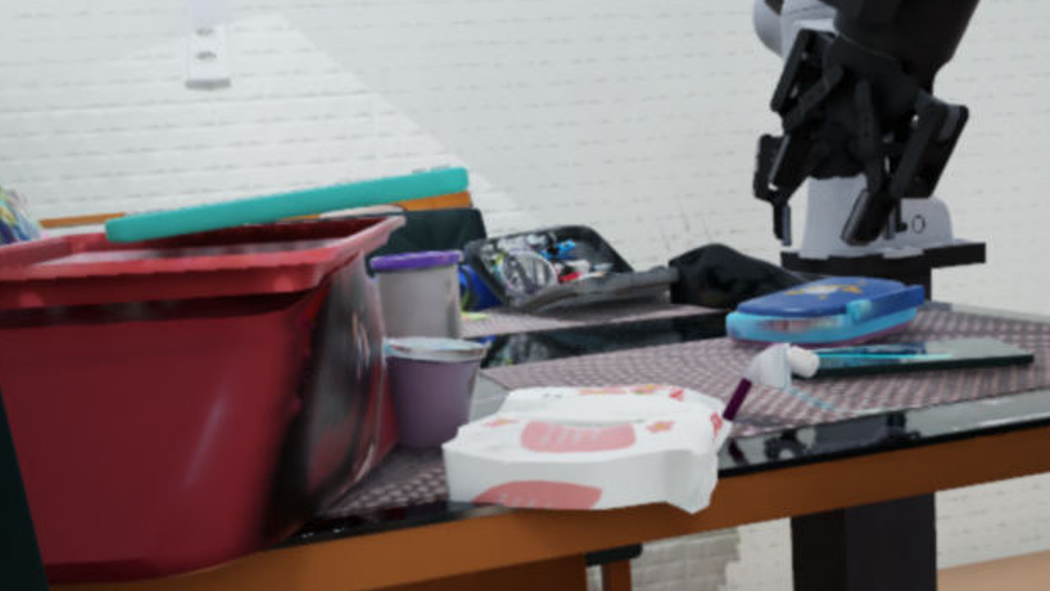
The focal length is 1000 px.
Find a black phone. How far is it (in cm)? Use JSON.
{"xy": [911, 357], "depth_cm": 67.6}
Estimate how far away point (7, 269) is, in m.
0.411
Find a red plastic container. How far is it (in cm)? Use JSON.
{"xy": [19, 286], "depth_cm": 42.2}
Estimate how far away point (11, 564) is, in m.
0.179
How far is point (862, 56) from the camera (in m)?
0.622
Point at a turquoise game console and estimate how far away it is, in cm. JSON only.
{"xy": [331, 197], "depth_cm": 57.9}
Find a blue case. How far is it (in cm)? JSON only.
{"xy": [821, 318], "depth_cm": 75.5}
